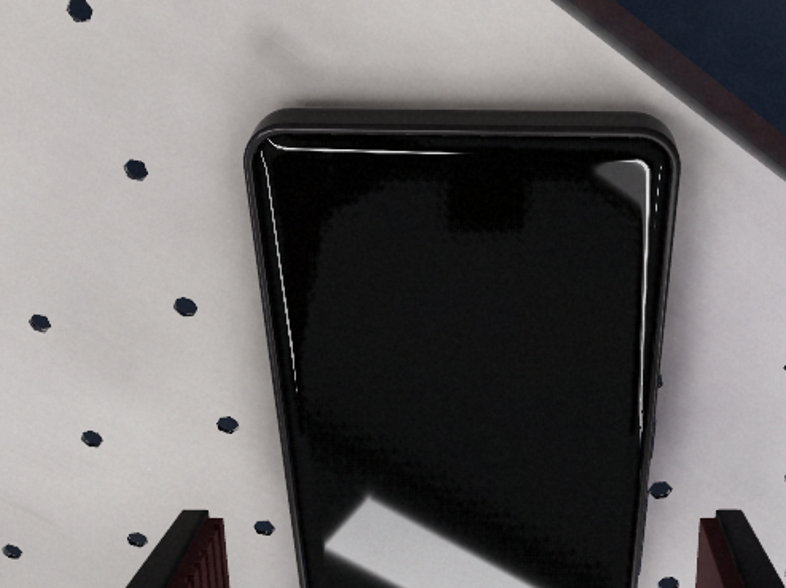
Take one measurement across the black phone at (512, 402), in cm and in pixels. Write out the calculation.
Actual size ≈ 7.1 cm
Edge pixels: (275, 402), (657, 402)
Size in pixels = 657 − 275 = 382 px
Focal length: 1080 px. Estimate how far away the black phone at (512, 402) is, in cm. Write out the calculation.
Depth = focal length × actual size / size in pixels = 1080 × 7.1 / 382 = 20.1 cm
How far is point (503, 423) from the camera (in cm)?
20.4
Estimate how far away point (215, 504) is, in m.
0.229
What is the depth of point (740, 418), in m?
0.216
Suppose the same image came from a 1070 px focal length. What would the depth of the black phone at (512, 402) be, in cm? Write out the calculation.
Depth = focal length × actual size / size in pixels = 1070 × 7.1 / 382 = 19.9 cm
